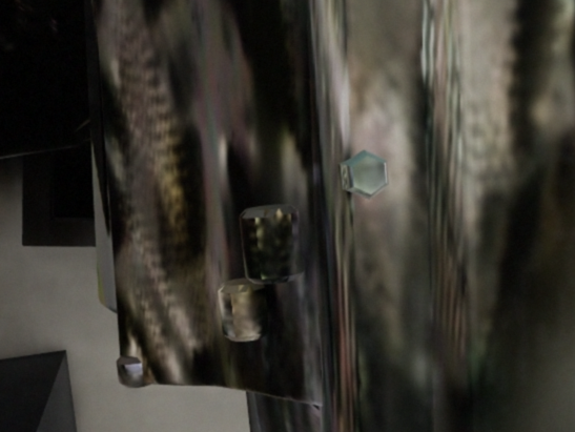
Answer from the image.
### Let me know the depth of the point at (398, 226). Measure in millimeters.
approx. 202 mm

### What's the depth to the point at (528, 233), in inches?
approx. 7.7 in

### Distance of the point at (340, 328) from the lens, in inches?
approx. 8.4 in

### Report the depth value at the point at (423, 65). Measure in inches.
approx. 7.7 in

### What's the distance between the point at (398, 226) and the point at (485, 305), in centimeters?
approx. 2.9 cm

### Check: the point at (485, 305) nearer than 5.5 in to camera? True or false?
false

